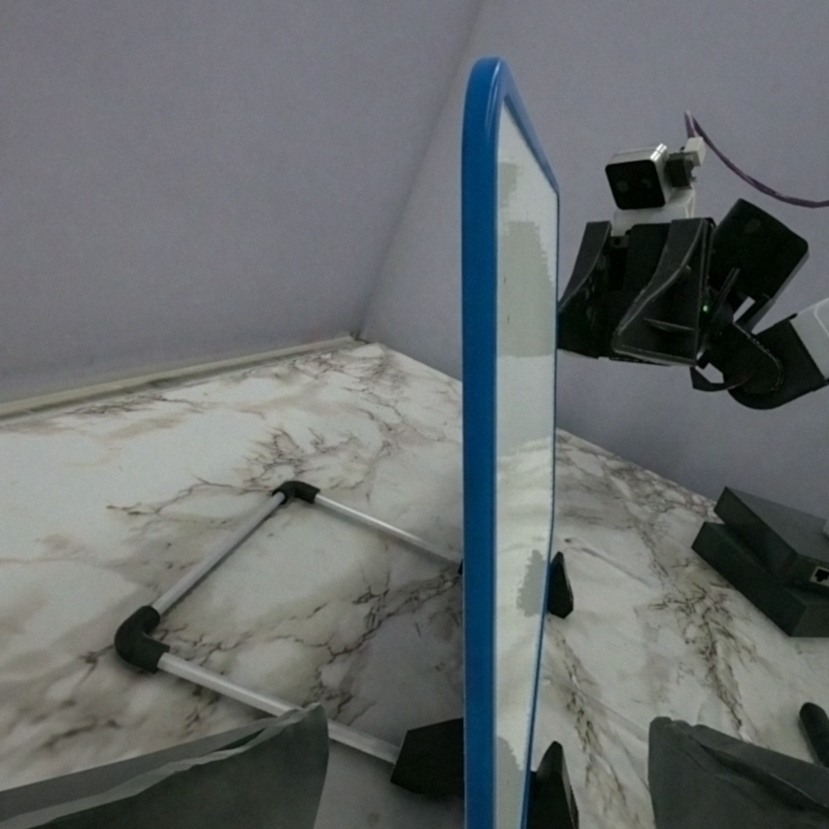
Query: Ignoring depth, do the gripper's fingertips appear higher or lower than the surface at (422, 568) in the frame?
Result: Lower
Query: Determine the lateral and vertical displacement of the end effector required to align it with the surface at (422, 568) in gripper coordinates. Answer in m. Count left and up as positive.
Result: 0.039, -0.153
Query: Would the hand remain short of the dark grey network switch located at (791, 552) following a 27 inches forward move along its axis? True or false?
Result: False
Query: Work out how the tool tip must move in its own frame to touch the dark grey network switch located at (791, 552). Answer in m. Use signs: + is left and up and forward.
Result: -0.207, -0.210, 0.312
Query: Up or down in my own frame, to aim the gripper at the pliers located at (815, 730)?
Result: down
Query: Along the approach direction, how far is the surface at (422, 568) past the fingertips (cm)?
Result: 22.2
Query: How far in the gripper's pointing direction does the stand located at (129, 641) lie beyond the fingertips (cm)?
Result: 10.6
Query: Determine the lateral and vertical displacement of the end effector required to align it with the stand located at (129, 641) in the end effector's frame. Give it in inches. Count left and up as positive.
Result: 4.9, -3.6
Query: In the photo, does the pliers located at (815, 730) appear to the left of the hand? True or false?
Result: False
